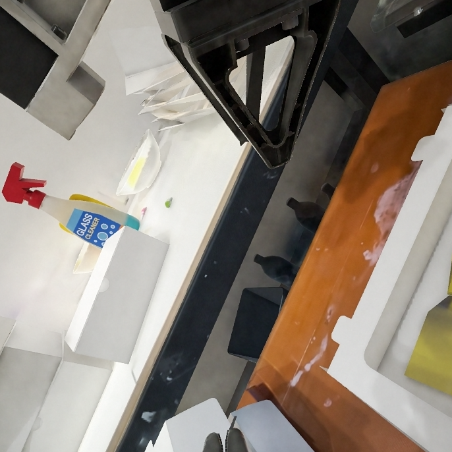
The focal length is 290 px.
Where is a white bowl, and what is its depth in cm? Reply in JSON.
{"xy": [145, 169], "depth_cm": 63.3}
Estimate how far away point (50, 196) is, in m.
0.547
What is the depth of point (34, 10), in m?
0.117
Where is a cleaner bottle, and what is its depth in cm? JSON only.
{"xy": [89, 218], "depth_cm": 56.0}
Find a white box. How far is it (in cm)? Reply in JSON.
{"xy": [0, 435], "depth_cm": 33.3}
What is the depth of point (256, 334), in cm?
95.7
